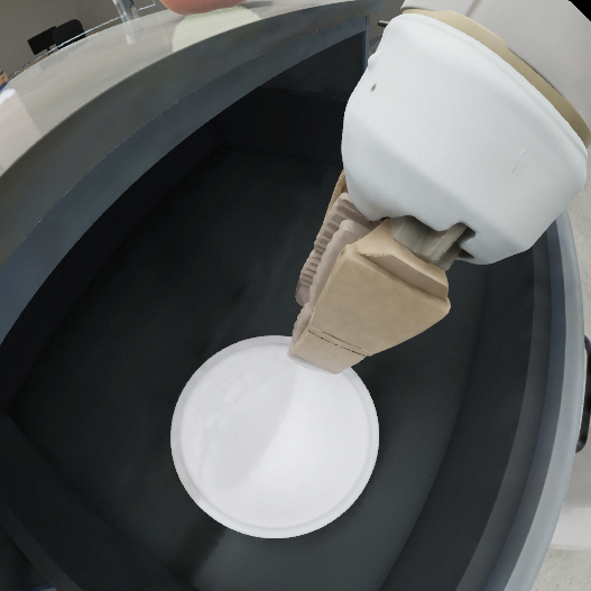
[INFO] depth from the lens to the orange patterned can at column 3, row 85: 20 centimeters
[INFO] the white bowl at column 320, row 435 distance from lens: 22 centimeters
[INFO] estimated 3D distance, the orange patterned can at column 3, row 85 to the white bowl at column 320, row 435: 50 centimeters
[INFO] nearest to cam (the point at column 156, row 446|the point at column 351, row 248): The point at column 351, row 248
